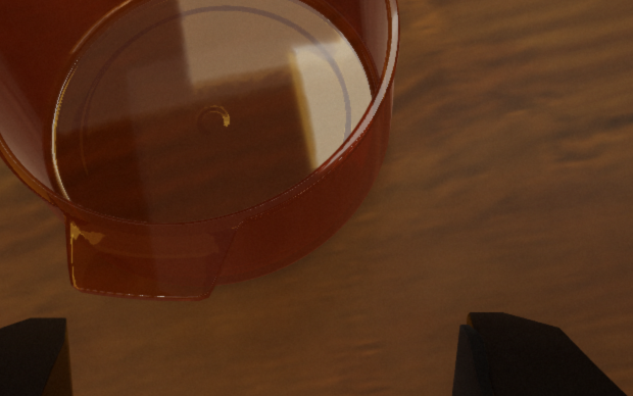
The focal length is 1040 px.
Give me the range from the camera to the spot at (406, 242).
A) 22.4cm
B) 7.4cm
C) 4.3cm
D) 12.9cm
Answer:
A
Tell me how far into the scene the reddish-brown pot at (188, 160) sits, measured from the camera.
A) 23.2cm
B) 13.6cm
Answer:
A
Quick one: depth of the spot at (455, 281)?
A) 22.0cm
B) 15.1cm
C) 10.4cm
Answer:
A
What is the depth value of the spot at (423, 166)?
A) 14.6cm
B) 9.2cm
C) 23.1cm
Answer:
C
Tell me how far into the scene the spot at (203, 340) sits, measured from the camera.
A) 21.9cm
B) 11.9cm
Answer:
A
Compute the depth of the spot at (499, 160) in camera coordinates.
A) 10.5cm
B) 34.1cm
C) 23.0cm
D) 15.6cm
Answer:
C
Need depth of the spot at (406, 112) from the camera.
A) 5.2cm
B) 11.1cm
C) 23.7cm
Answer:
C
